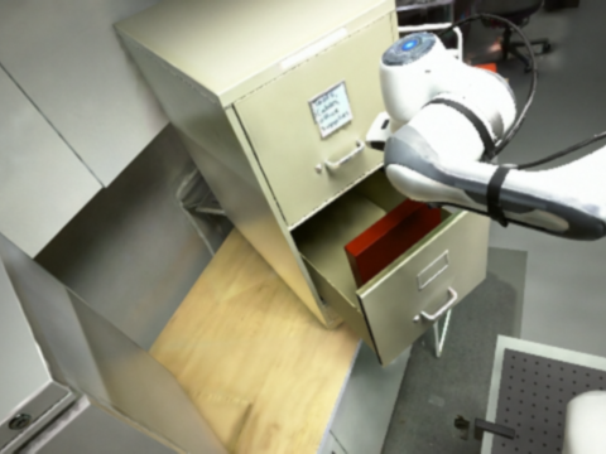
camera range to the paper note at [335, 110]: 78.4 cm.
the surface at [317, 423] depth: 101.9 cm.
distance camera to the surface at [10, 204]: 96.8 cm.
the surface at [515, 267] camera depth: 211.4 cm.
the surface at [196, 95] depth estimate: 77.3 cm.
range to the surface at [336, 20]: 72.2 cm.
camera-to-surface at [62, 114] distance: 104.4 cm.
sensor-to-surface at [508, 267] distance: 212.7 cm.
